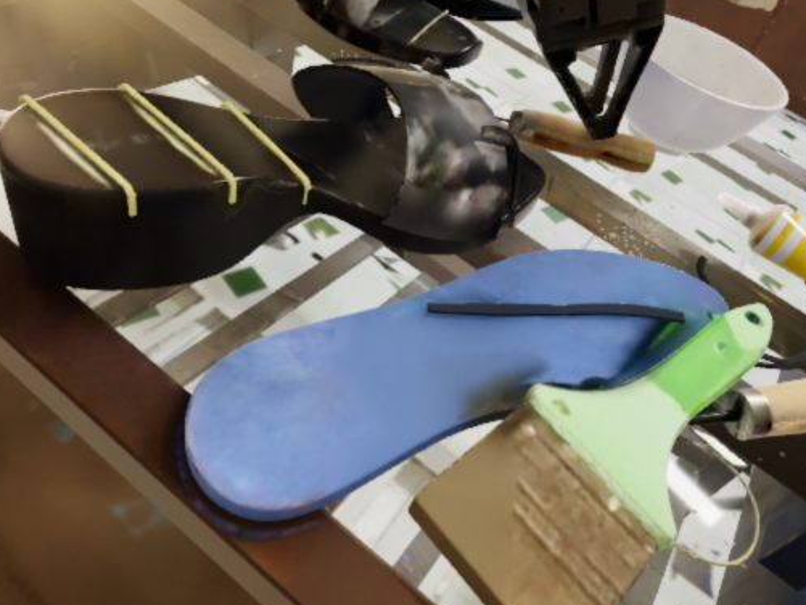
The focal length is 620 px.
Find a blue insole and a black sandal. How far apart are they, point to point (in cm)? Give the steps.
Blue insole: at (269, 433), depth ≈ 19.0 cm
Black sandal: at (459, 181), depth ≈ 25.3 cm
Gap in the image plane ≈ 10.3 cm
Depth gap = 25.3 - 19.0 = 6.3 cm
Total distance = √(gap in the image plane² + depth gap²) = √(10.3² + 6.3²) = 12.1 cm
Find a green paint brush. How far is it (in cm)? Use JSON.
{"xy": [560, 531], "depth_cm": 18.8}
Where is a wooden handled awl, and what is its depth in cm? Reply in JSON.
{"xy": [633, 147], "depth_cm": 37.8}
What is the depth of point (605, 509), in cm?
19.7
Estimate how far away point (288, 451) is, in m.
0.188
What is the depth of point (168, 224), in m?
0.204
